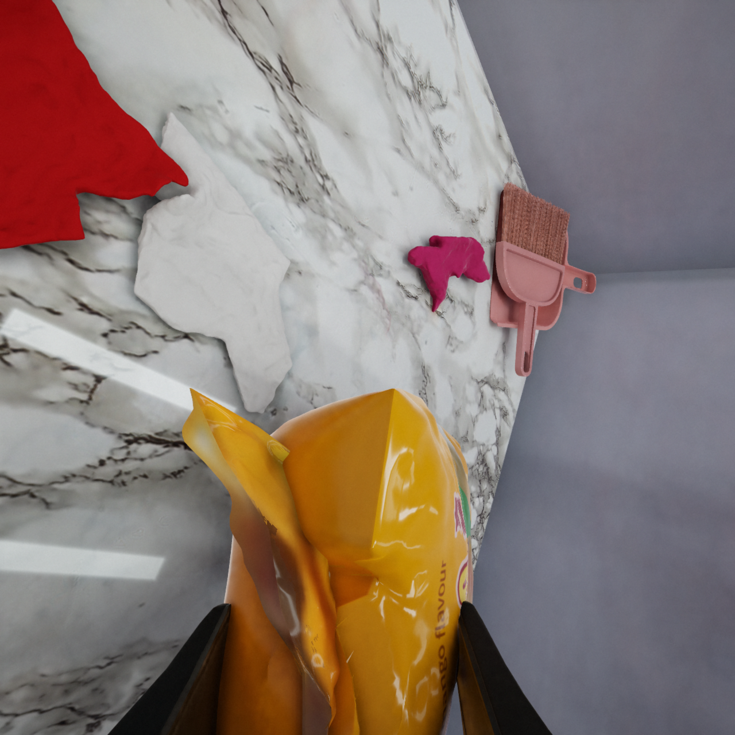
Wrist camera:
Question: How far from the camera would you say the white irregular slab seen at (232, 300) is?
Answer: Approx. 0.20 m

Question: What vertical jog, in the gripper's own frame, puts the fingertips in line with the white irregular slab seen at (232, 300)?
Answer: 0.11 m up

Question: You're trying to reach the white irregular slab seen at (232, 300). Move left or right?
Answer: Left

